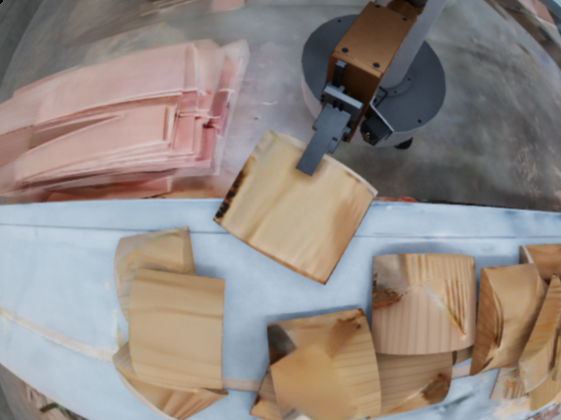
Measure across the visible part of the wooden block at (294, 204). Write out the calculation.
Actual size ≈ 12.7 cm
Endpoints: (238, 172), (352, 237)
Size in pixels = sqrt((352 - 238)^2 + (237 - 172)^2) = 131 px
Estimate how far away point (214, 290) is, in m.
0.232
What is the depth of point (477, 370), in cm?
22.5
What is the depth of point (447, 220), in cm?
27.9
